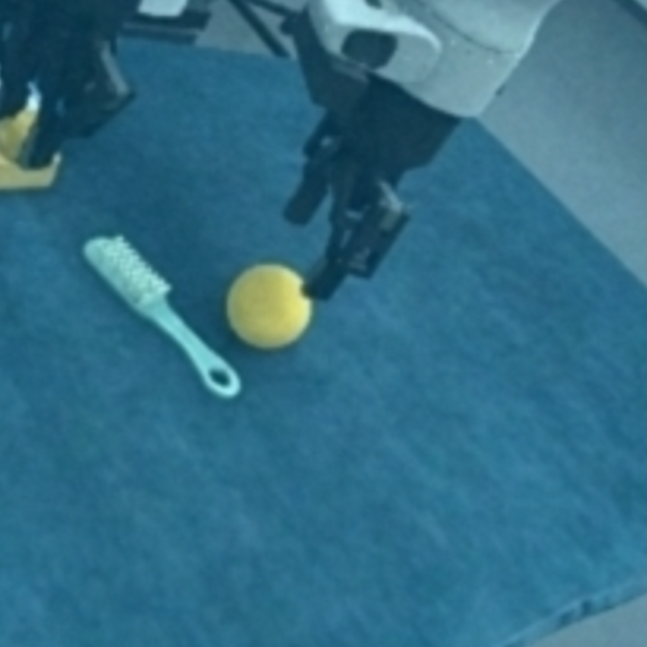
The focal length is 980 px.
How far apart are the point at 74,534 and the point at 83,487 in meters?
0.036

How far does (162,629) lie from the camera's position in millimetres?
543

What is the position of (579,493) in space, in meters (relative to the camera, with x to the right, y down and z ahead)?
(0.216, 0.146, 0.854)

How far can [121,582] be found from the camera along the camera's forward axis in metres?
0.551

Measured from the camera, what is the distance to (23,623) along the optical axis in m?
0.501

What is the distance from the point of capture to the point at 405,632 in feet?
2.094

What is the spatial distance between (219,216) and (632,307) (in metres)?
0.558

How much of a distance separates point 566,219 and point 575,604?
64.6 centimetres

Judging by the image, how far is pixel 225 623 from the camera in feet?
1.867

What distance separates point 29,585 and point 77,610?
2.9cm

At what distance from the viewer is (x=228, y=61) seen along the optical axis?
111.5 cm

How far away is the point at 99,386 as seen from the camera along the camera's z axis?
65.0cm

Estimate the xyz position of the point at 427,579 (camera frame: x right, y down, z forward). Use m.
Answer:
(0.071, 0.178, 0.684)

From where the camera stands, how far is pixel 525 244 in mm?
1164
